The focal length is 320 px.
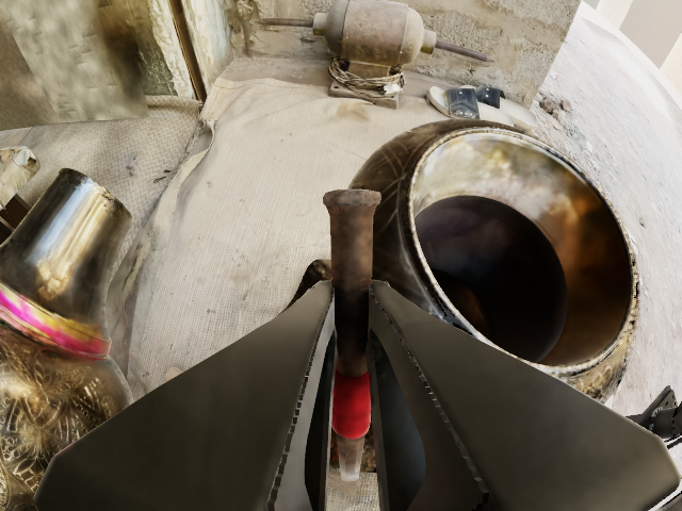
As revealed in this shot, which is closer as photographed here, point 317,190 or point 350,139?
point 317,190

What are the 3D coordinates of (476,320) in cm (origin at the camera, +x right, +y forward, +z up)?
(14.7, 31.7, -7.1)

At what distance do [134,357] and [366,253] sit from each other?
0.501 m

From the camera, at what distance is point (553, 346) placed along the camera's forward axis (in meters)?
0.159

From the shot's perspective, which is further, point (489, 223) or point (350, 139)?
point (350, 139)

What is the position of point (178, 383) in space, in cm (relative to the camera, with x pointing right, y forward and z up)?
(-1.7, 2.9, -1.4)

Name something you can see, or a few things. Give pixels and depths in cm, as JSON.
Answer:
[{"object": "slipper", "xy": [524, 122], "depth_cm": 69.9}, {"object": "bench grinder", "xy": [401, 37], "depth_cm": 53.3}]

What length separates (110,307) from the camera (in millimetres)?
457

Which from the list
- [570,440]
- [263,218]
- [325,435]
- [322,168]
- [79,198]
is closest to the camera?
[570,440]

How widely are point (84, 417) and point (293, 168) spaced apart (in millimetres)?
528

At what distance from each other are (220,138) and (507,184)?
608 millimetres

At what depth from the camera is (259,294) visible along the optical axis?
1.559 feet

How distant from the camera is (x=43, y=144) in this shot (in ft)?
2.246

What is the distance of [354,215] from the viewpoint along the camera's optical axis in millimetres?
75

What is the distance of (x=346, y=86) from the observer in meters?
0.677

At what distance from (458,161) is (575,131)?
1790mm

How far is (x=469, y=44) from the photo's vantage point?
647mm

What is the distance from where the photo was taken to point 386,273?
0.119m
